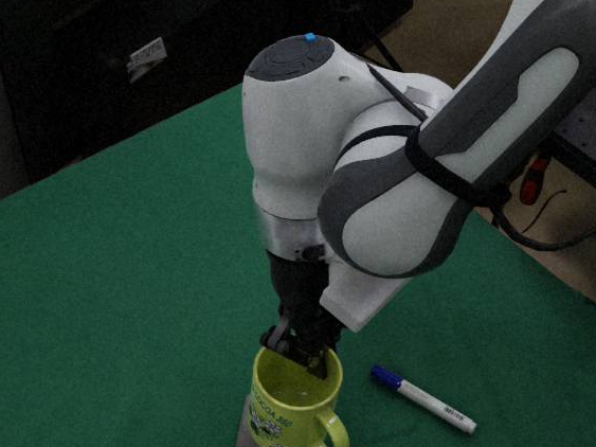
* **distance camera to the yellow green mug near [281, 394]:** 0.98 metres
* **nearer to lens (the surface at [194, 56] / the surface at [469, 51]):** The surface at [194, 56]
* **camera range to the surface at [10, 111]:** 2.08 metres
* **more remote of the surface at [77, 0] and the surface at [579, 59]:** The surface at [77, 0]
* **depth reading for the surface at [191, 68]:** 2.12 metres
